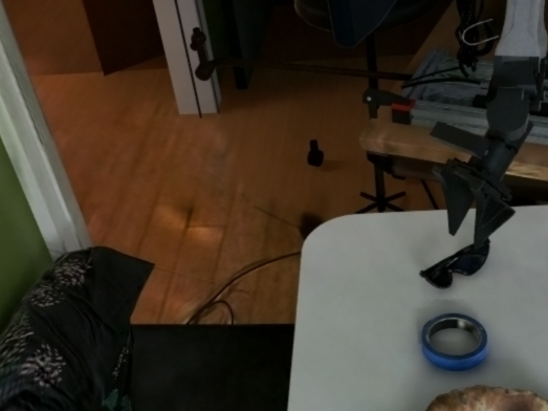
<question>For this image, determine the depth of the dark floral cushion at (59, 393). [metres]</question>
<answer>~1.32 m</answer>
<question>distance from camera to the black sunglasses at (441, 279), in metres?</question>
<answer>~1.34 m</answer>
<question>How far is the black sunglasses at (441, 279) to the dark floral cushion at (59, 393), in metres?</question>
<answer>~0.66 m</answer>
<question>the depth at point (518, 382), in metres?</question>
<answer>~1.16 m</answer>
<question>How far is the blue tape roll at (476, 353) located from point (388, 362), in metres?</question>
<answer>~0.13 m</answer>
